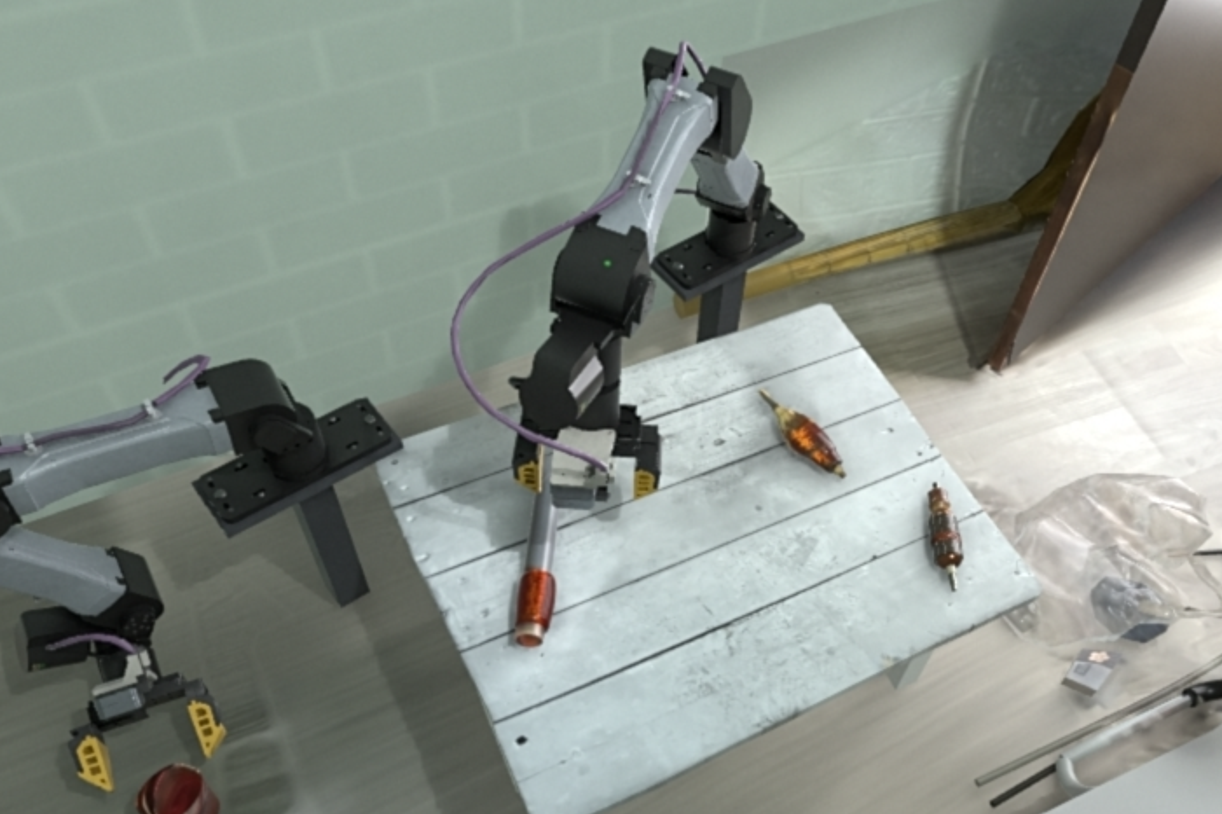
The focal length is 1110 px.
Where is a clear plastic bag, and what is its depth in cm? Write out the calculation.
Pixel: (1095, 575)
Opposite edges: (1091, 475), (1124, 632)
Apparent span = √((1124 − 1091)² + (632 − 475)²) = 160 px
True span ≈ 24.0 cm
Depth = focal length × true span ÷ apparent span = 1110 × 24.0 ÷ 160 = 166.5 cm
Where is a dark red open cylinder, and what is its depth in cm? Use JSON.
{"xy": [166, 804], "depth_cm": 127.8}
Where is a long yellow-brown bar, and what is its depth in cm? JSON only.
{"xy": [1041, 193], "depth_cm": 202.9}
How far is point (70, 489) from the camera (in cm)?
105.1
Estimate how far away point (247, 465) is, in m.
1.213
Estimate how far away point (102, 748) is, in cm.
122.9
